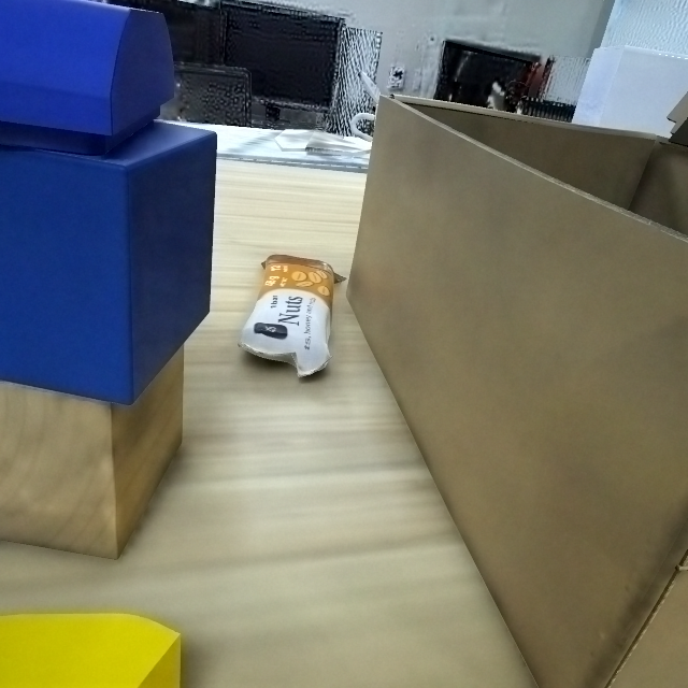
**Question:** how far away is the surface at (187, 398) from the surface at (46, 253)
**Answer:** 0.115 metres

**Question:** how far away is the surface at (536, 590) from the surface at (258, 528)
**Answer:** 0.077 metres

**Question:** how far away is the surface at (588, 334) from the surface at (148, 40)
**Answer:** 0.110 metres

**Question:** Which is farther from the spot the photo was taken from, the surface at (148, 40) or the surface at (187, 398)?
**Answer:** the surface at (187, 398)

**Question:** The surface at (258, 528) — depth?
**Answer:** 0.166 metres

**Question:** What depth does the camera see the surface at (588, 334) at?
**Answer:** 0.120 metres

